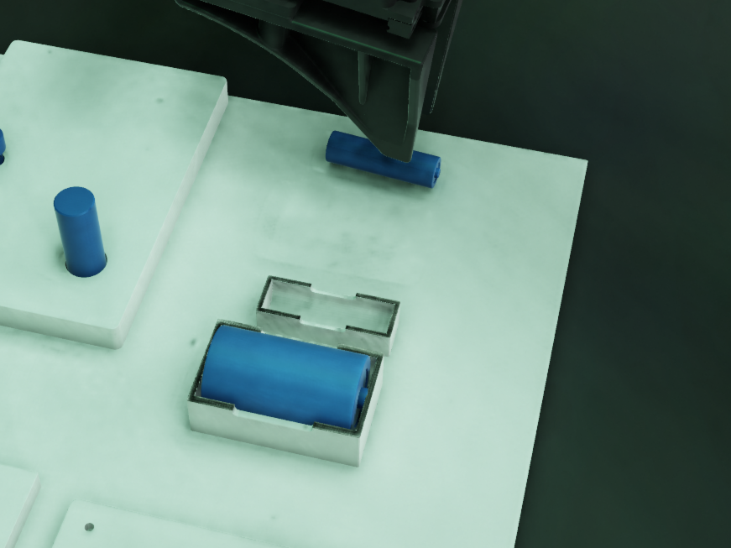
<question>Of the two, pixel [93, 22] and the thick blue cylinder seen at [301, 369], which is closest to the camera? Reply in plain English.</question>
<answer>Should be the thick blue cylinder seen at [301, 369].</answer>
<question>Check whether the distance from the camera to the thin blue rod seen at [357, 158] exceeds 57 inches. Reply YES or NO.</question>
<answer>NO.</answer>
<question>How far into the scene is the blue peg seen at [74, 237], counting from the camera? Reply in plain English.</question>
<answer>The camera is 21.5 inches from the blue peg seen at [74, 237].</answer>
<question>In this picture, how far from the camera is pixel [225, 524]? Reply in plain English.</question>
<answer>The camera is 20.1 inches from pixel [225, 524].</answer>
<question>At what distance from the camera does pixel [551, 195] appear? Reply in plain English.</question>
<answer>It's about 24.3 inches away.</answer>
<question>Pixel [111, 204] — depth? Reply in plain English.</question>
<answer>23.2 inches, roughly.</answer>
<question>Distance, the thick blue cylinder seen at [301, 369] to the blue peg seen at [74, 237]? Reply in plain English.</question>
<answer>It comes to 4.2 inches.</answer>
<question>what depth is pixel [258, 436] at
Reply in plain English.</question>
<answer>Close to 20.8 inches.</answer>
